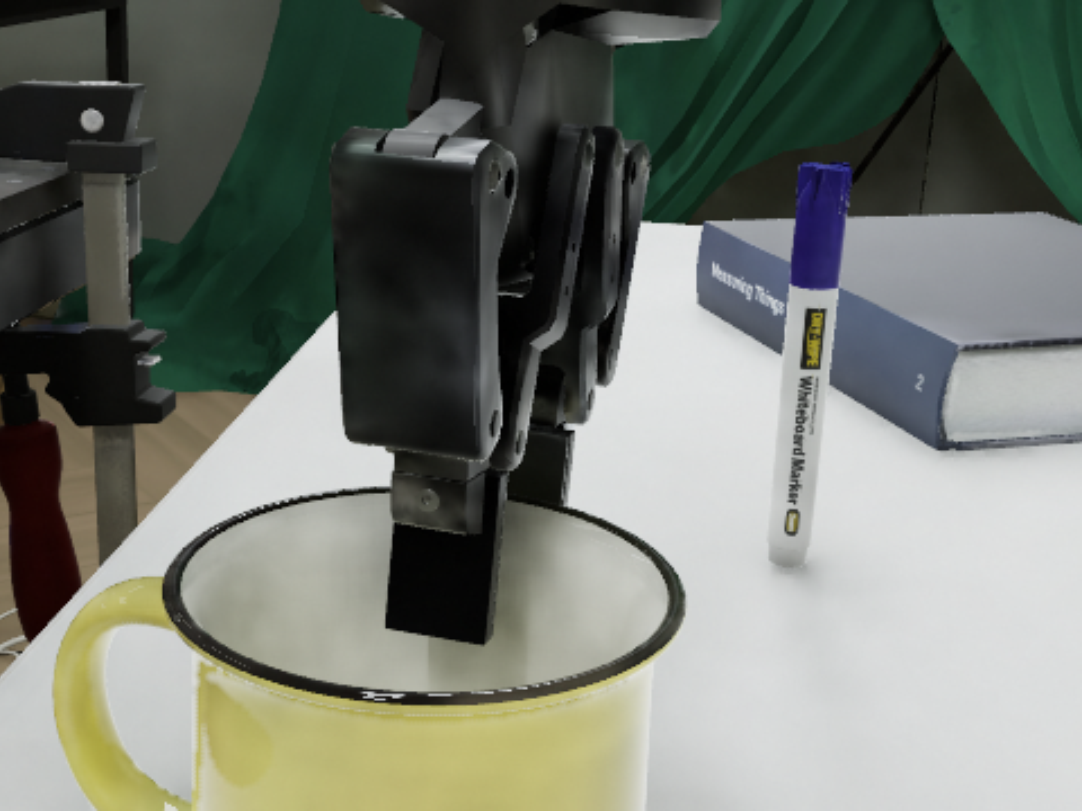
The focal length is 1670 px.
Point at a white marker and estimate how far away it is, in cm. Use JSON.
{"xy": [810, 370], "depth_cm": 52.2}
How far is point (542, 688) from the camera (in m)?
0.271
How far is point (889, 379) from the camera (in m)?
0.690
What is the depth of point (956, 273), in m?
0.768
